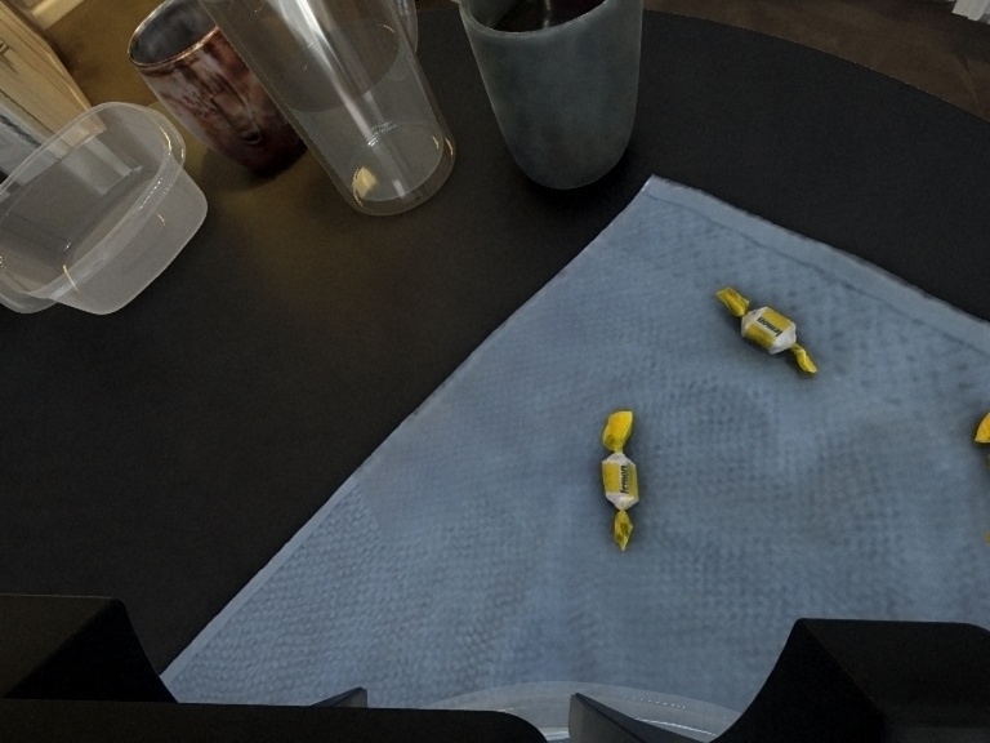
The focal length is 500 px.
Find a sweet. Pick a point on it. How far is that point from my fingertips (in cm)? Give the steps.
Where the fingertips would meet: at (468, 704), depth: about 13.9 cm
Sweet: at (620, 479), depth: about 22.1 cm
Forward = object depth - fingertip depth = 22.1 - 13.9 = 8.2 cm
Right of the fingertips: about 6.3 cm
Down from the fingertips: about -4.5 cm
Total distance = sqrt(forward^2 + right^2 + down^2) = sqrt(8.2^2 + 6.3^2 + (-4.5)^2) = 11.3 cm
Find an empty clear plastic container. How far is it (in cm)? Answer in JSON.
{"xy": [90, 230], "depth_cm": 44.9}
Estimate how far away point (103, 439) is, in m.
0.342
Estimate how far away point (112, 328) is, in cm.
38.7
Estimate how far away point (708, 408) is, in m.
0.233
